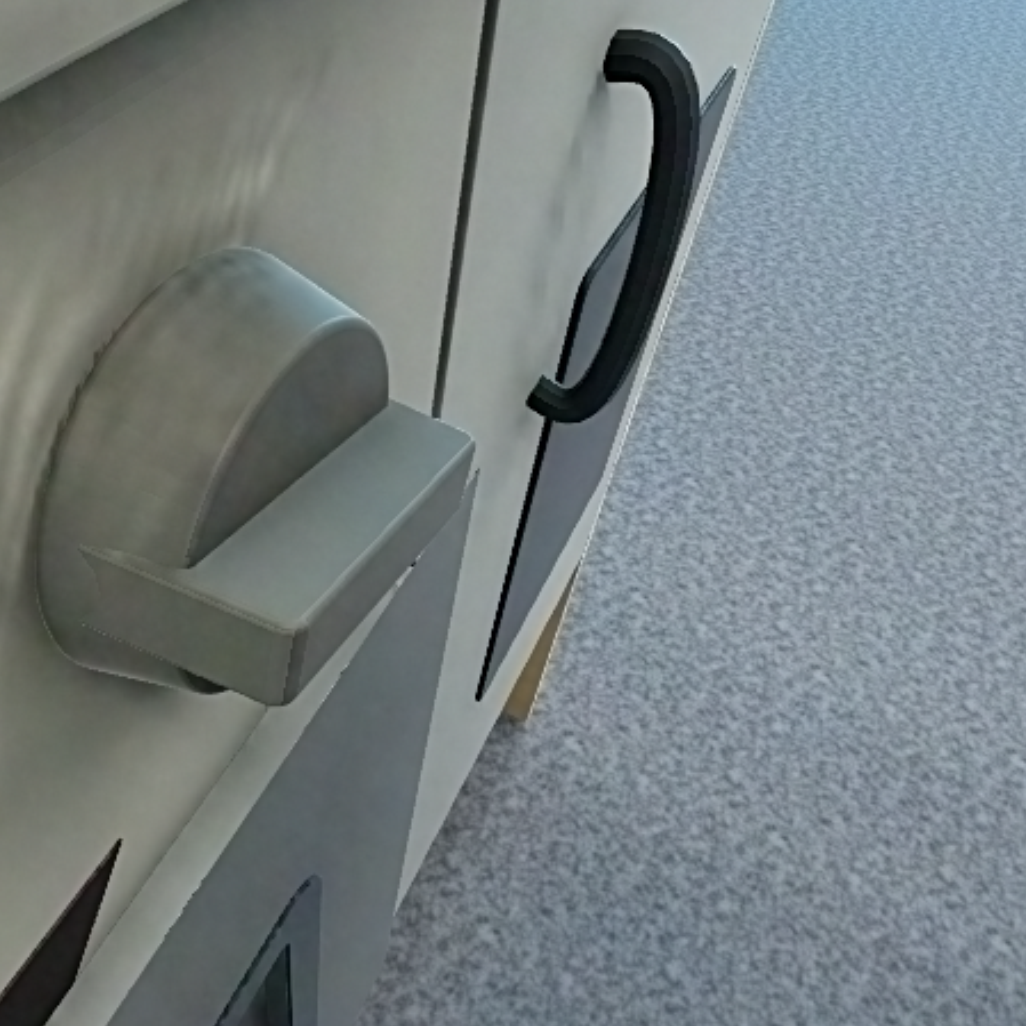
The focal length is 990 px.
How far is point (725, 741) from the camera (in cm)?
76.2
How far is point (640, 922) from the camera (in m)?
0.67
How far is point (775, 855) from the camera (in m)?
0.71
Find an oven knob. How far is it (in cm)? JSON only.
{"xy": [213, 417], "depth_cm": 7.5}
